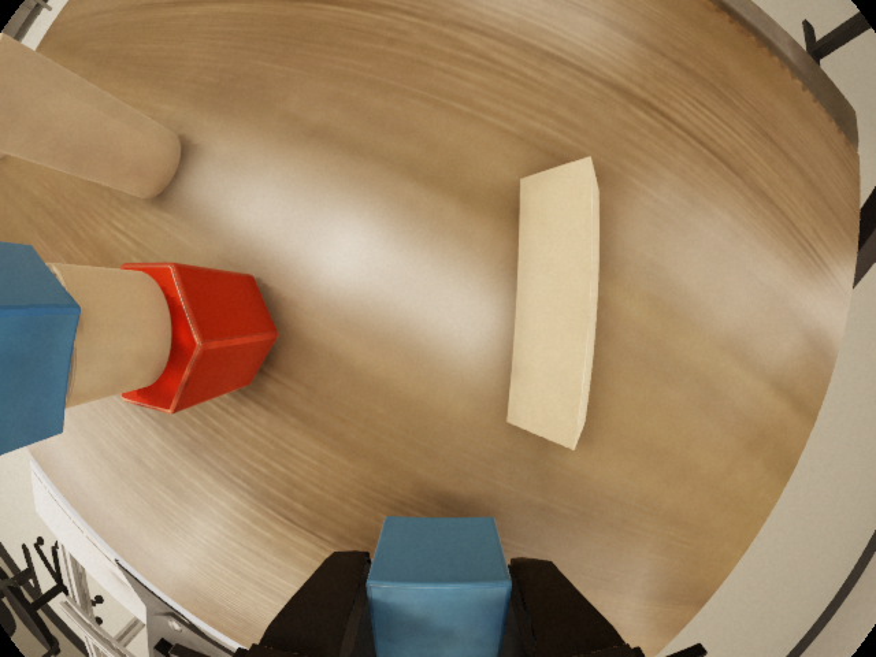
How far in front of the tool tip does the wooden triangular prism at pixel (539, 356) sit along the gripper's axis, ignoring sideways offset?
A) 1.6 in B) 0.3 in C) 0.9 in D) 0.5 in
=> C)
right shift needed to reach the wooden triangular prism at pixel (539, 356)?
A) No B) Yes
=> B)
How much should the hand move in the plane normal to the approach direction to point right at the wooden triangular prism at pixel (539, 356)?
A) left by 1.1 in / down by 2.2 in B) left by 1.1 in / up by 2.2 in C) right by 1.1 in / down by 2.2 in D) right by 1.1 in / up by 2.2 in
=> D)
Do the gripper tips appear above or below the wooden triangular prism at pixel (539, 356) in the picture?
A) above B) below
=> B)
